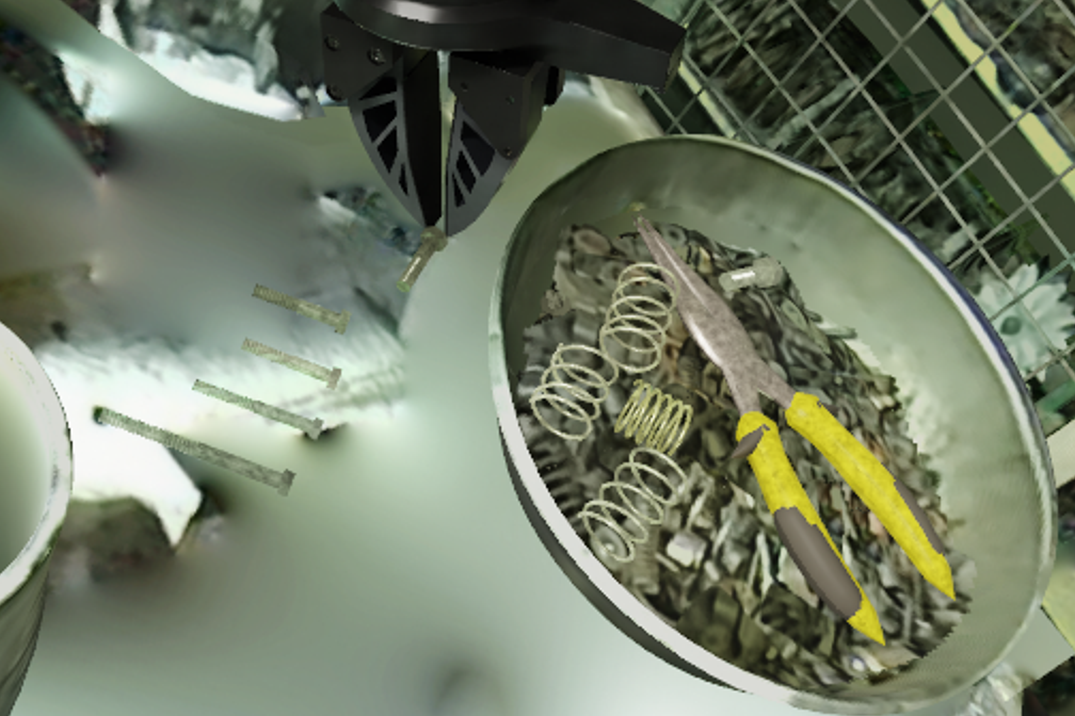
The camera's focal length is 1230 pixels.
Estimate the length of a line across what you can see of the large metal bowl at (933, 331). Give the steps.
True size: about 24.4 cm
Edge pixels: (534, 200), (997, 663)
Size in the image = sqrt((997 - 534)^2 + (663 - 200)^2) = 655 px
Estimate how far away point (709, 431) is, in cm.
47.2
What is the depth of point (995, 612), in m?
0.472
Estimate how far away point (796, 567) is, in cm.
46.0
